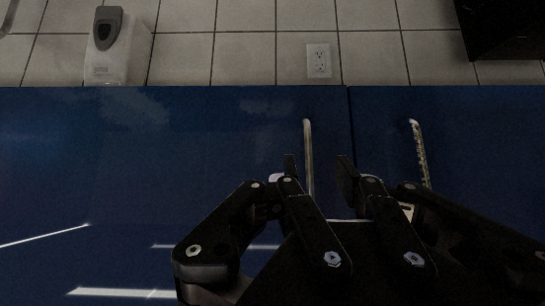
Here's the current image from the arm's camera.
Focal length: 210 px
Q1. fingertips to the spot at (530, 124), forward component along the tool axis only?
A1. 7.8 cm

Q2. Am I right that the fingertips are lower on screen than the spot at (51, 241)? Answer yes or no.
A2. no

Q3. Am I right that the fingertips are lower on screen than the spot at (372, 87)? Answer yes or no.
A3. yes

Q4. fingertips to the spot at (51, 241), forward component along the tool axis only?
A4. 1.4 cm

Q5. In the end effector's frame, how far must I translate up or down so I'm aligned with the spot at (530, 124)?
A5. 1.5 cm up

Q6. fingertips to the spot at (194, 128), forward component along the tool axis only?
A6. 7.2 cm

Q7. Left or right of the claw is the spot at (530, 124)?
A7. right

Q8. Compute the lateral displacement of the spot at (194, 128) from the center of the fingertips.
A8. 12.1 cm to the left

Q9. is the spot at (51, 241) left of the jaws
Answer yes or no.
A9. yes

